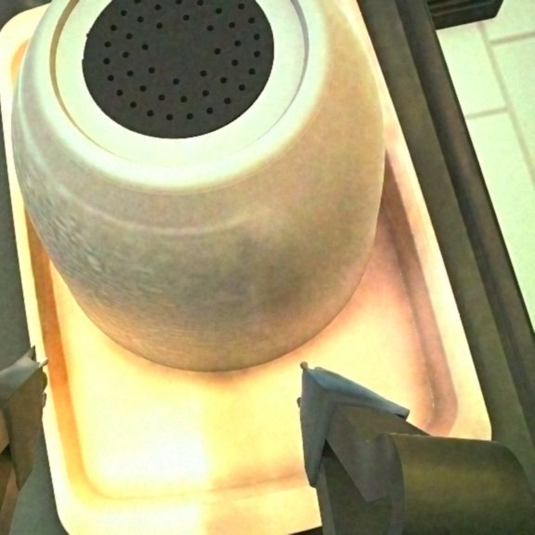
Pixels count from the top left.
Is the gripper to the left of the spot at pixel <72, 117> in the image? Write 1 for yes and 0 for no.
Answer:
0
Please tell me if, in the camera image, the end effector must shift up or down to be aimed at the container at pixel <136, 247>.
Answer:
up
Project the fingertip-to-container vector onto the approach axis: how long is it in centimeters?
Answer:
roughly 0.7 cm
Fingers closer to the spot at pixel <422, 166> or the spot at pixel <329, 160>?
Answer:
the spot at pixel <329, 160>
left/right distance from the fingertips to the container
[centimeters]
Answer:
0.9 cm to the left
Depth estimate for the spot at pixel <72, 117>, please. [centimeters]
Answer:
roughly 18.5 cm
